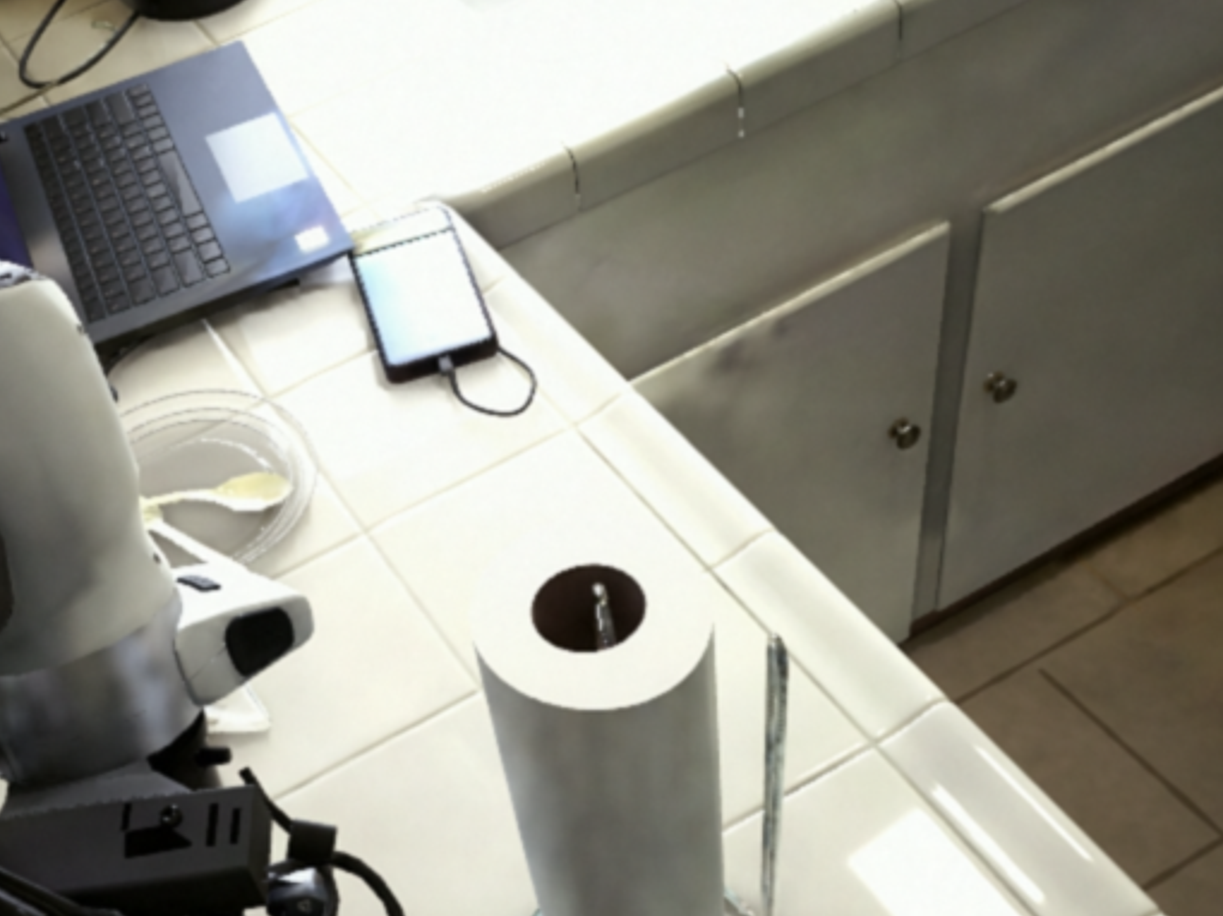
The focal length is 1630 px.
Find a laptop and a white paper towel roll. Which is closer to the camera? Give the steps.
Laptop: at (166, 229), depth ~ 122.9 cm
White paper towel roll: at (643, 845), depth ~ 63.2 cm
Depths: 63.2 < 122.9
Closer to the camera: white paper towel roll
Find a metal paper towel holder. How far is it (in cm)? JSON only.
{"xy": [778, 684], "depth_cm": 63.0}
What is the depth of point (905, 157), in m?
1.440
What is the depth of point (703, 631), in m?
0.576
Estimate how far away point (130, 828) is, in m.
0.534
